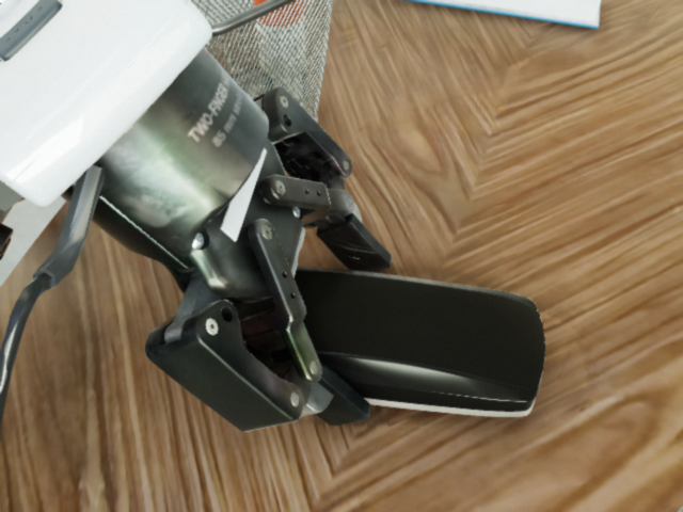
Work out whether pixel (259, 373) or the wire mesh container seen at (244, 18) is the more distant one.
the wire mesh container seen at (244, 18)

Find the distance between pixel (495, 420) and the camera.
roughly 335 millimetres

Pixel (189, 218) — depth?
roughly 250 millimetres

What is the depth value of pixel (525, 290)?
roughly 380 millimetres

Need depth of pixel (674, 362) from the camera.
roughly 354 millimetres

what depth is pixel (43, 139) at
roughly 170 millimetres

